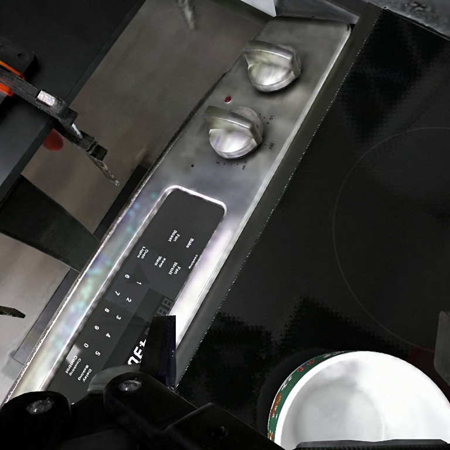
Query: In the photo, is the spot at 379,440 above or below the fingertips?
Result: below
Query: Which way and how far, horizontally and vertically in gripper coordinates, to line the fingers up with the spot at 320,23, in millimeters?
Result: 84 to the right; 152 up
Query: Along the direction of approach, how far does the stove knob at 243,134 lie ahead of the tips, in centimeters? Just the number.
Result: 29.1
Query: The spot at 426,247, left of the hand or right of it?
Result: right
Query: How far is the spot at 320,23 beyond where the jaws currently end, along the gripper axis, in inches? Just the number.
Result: 14.2
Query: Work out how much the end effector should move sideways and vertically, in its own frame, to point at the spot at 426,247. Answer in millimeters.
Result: 161 to the right; 48 down
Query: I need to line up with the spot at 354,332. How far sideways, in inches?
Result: 3.6 to the right
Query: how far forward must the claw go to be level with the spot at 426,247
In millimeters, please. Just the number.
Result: 245
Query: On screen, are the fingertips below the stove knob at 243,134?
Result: yes
